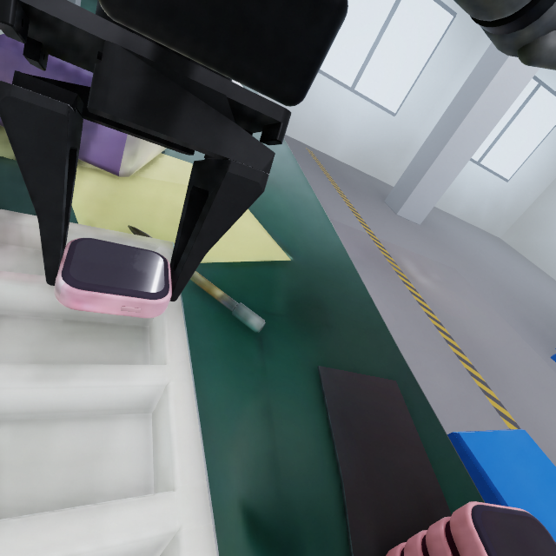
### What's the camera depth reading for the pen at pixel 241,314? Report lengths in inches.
~10.6 inches

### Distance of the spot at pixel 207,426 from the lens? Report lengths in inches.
~7.6 inches

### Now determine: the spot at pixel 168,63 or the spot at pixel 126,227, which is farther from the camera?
the spot at pixel 126,227

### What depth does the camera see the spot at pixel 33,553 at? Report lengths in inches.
~4.1 inches

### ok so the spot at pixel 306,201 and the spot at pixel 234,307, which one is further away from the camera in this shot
the spot at pixel 306,201

